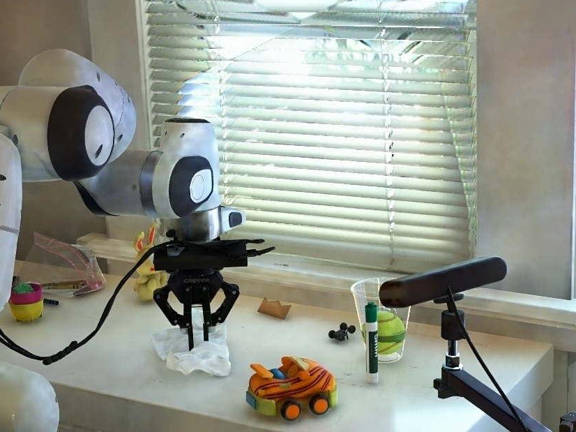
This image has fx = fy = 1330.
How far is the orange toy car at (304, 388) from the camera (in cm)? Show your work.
Real span ≈ 12.4 cm
Opposite edges: (247, 388), (337, 388)
Apparent span = 337 - 247 = 90 px
Distance from the camera = focal length * real span / apparent span = 1330 * 12.4 / 90 = 183.2 cm
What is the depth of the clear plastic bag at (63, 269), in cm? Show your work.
Real span ≈ 15.0 cm
Opposite edges: (25, 258), (106, 282)
Apparent span = sqrt((106 - 25)^2 + (282 - 258)^2) = 84 px
Distance from the camera = focal length * real span / apparent span = 1330 * 15.0 / 84 = 237.5 cm
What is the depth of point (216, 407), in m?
1.861
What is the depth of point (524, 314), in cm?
199.0
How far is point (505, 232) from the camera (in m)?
2.024
